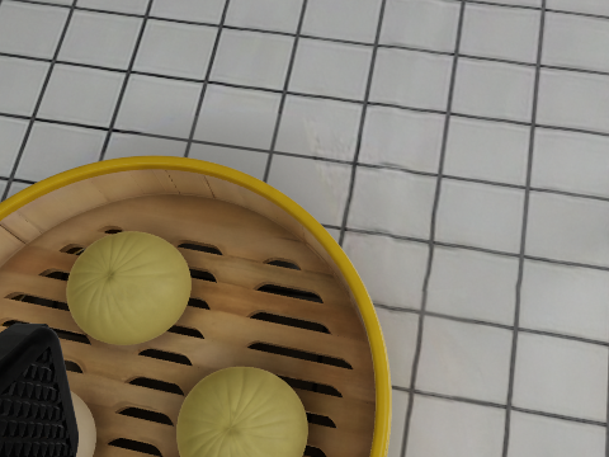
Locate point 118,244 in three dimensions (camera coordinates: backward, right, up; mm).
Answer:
(-318, -84, -7)

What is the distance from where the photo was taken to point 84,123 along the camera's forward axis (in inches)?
16.13

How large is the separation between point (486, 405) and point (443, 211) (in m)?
0.103

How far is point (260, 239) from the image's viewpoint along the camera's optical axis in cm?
34.9

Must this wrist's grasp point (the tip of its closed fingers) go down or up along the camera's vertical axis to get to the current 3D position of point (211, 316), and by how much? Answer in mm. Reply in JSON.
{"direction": "down", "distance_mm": 22}

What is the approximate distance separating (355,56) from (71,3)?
0.594 ft

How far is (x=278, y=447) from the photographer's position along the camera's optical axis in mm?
284

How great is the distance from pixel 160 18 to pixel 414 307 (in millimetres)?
235

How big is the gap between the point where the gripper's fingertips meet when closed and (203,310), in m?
0.250

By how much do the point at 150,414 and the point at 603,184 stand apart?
266mm

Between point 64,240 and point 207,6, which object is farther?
point 207,6

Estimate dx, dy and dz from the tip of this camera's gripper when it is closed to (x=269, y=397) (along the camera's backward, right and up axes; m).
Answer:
(-0.195, -0.019, -0.050)

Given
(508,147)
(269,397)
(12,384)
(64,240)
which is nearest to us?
(12,384)

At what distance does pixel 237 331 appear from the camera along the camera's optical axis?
33.3 centimetres

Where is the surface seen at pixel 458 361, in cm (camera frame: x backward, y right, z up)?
(-34.7, 7.7, -6.6)

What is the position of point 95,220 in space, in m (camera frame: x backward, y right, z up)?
(-0.359, -0.106, 0.004)

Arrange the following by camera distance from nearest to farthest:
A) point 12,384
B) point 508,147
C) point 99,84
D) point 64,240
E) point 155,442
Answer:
1. point 12,384
2. point 155,442
3. point 64,240
4. point 508,147
5. point 99,84

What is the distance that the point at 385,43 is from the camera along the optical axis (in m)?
0.415

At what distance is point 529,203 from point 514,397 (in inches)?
4.08

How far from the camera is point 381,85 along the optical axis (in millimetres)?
406

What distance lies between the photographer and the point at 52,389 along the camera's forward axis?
9.0cm

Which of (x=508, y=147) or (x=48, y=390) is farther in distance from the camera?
(x=508, y=147)

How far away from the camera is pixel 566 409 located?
0.336 m

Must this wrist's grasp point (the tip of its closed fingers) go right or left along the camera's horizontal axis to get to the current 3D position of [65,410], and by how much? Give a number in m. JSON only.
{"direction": "left", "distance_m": 0.036}

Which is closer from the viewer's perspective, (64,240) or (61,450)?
(61,450)

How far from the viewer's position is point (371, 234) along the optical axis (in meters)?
0.374

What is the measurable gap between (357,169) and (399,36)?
9.1cm
